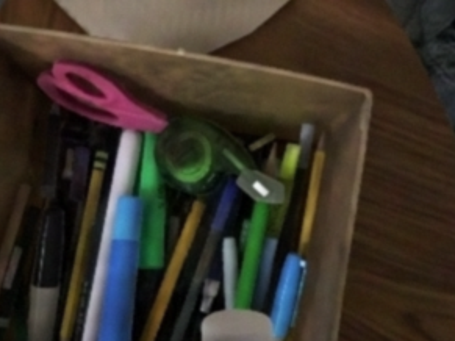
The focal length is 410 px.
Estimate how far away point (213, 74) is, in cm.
21.4
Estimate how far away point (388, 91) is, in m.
0.311
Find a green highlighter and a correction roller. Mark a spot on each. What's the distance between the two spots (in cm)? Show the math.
Green highlighter: at (150, 246), depth ≈ 24.5 cm
Correction roller: at (194, 154), depth ≈ 24.6 cm
Difference in the image plane ≈ 6.1 cm
Depth difference = 24.6 − 24.5 = 0.1 cm
Total distance = √(difference in the image plane² + depth difference²) = √(6.1² + 0.1²) = 6.1 cm
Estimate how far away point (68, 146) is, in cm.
26.1
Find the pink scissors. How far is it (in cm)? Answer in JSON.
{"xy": [128, 116], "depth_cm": 24.9}
